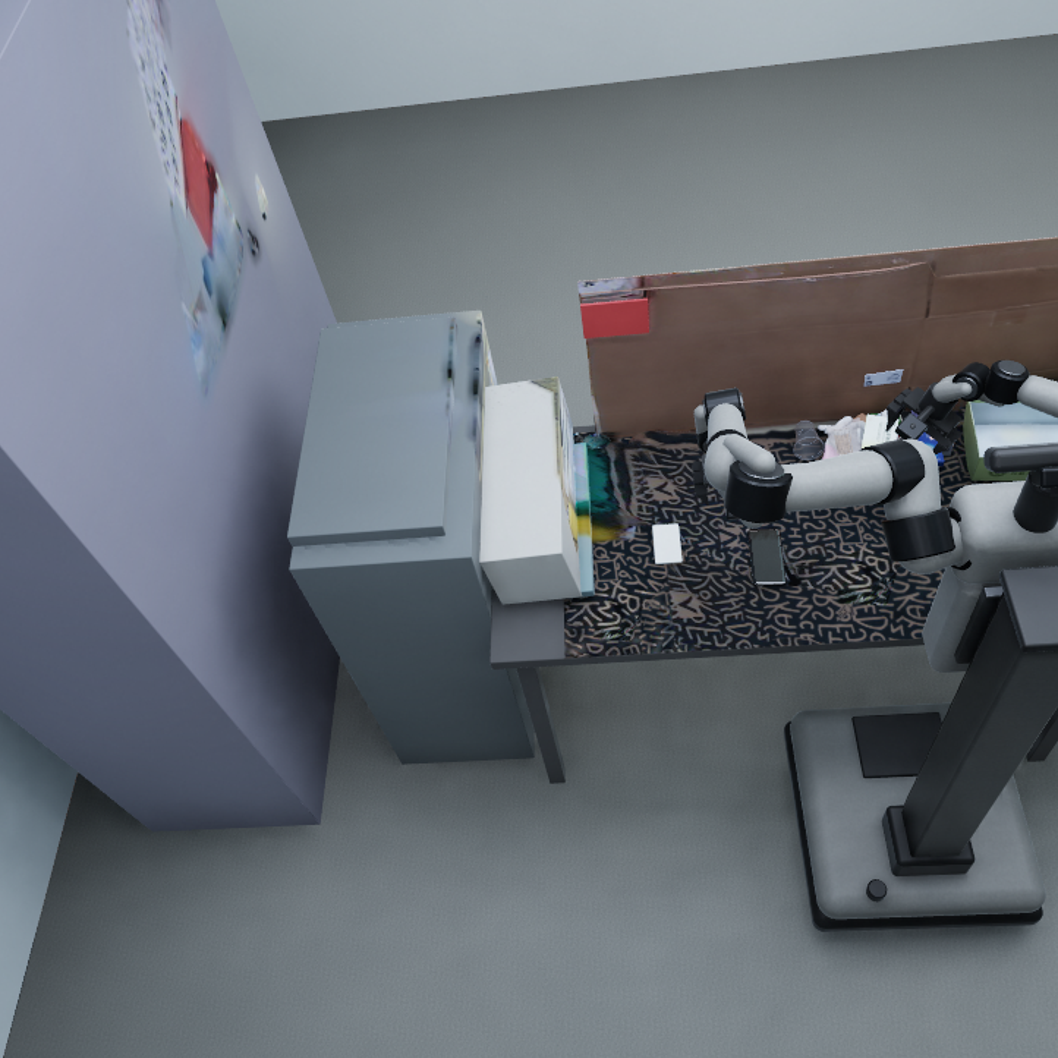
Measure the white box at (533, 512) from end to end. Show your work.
Physical size ≈ 47.8 cm
Opposite edges: (527, 381), (538, 600)
Size in the image = sqrt((538 - 527)^2 + (600 - 381)^2) = 219 px
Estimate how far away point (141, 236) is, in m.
1.936
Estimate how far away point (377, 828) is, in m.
2.688
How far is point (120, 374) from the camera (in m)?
1.820
